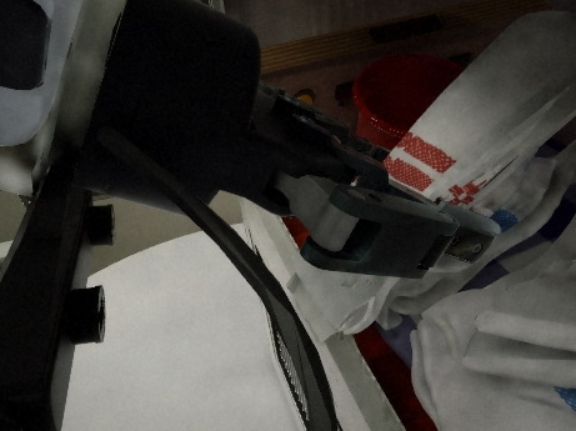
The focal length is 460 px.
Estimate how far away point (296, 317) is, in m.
0.09
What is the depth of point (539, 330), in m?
0.17
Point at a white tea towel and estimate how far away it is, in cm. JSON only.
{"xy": [496, 138], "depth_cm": 18.7}
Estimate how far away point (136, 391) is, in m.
0.61
